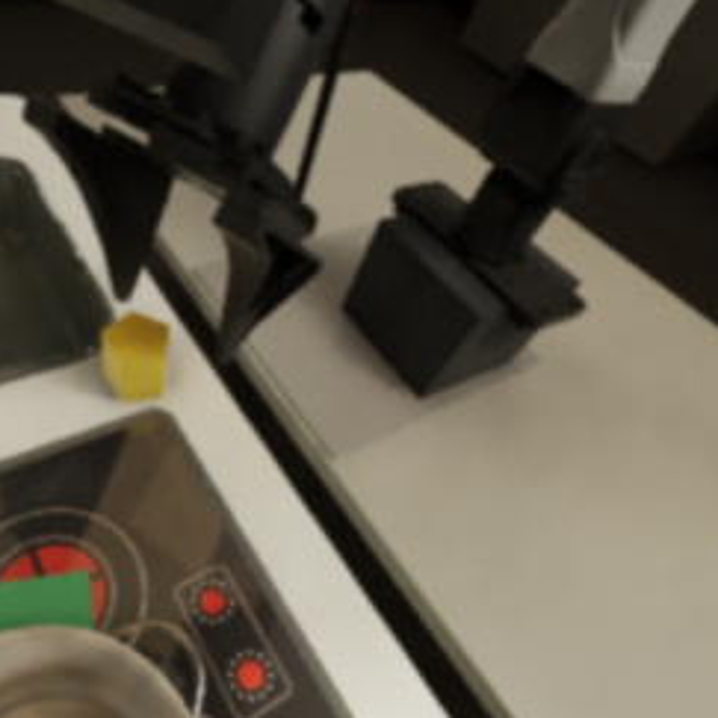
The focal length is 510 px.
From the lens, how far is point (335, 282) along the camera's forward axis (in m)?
0.64

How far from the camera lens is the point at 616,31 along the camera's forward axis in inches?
15.37

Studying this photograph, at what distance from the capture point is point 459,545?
18.03 inches

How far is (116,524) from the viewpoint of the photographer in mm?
232

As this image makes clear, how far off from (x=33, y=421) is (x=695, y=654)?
0.54m

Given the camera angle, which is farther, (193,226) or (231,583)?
(193,226)

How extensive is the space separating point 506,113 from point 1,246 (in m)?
0.43

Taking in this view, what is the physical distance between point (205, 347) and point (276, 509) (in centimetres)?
84.9

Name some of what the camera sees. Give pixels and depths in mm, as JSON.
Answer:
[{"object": "yellow block", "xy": [131, 344], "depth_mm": 268}]

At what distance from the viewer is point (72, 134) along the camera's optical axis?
20.8cm

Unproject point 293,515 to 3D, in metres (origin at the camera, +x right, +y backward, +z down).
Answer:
(-0.044, -0.280, 0.092)

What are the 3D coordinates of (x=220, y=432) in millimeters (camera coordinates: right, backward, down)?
(-93, -297, 48)

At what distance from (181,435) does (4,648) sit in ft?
0.49

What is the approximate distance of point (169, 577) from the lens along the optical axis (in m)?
0.23

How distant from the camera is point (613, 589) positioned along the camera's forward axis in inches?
19.21

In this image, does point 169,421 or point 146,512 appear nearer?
point 146,512

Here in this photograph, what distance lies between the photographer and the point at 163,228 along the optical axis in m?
0.60
